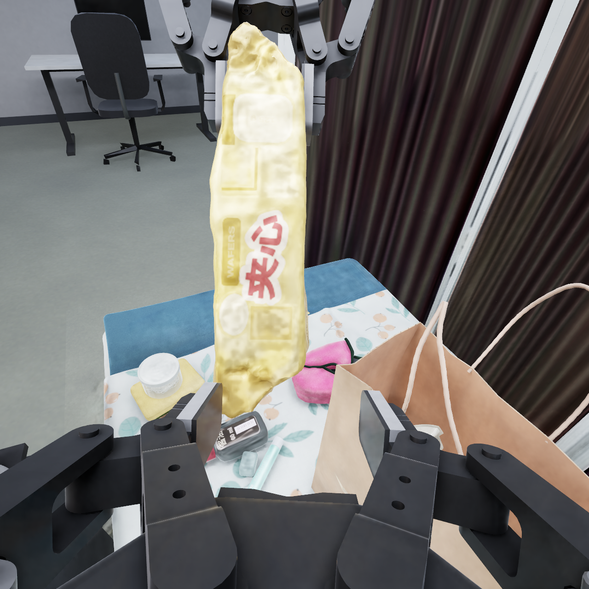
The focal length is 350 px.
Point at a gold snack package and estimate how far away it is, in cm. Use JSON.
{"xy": [271, 356], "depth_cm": 17.0}
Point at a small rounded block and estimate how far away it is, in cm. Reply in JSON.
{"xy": [245, 462], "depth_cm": 47.9}
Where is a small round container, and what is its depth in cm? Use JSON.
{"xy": [157, 394], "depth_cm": 53.3}
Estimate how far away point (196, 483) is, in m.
0.070
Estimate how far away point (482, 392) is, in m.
0.304
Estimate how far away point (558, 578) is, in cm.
6.8
